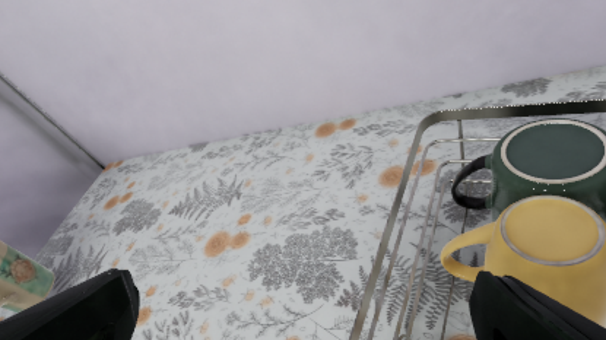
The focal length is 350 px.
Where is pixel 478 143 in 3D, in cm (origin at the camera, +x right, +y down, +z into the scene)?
(22.8, -3.4, 46.4)

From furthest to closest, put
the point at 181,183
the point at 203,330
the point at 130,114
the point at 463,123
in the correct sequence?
1. the point at 130,114
2. the point at 181,183
3. the point at 463,123
4. the point at 203,330

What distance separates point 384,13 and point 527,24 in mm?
177

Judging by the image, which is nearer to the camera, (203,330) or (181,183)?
(203,330)

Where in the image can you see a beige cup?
[0, 276]

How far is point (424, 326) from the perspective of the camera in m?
0.336

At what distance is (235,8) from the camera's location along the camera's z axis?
52.7 centimetres

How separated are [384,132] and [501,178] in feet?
0.917

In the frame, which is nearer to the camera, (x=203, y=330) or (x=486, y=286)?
(x=486, y=286)

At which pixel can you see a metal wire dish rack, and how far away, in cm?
(583, 108), 30.6 cm

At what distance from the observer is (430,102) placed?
1.836 ft

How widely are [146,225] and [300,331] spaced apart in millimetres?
395

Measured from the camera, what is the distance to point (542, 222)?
22.8 cm

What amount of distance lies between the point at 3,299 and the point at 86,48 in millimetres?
435

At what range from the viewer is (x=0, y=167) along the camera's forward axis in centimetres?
72.2

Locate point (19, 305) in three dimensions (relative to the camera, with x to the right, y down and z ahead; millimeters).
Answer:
(-445, 214, 543)

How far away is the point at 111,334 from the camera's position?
8.5cm

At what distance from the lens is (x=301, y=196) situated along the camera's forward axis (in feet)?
1.743

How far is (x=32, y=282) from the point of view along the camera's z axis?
550 mm
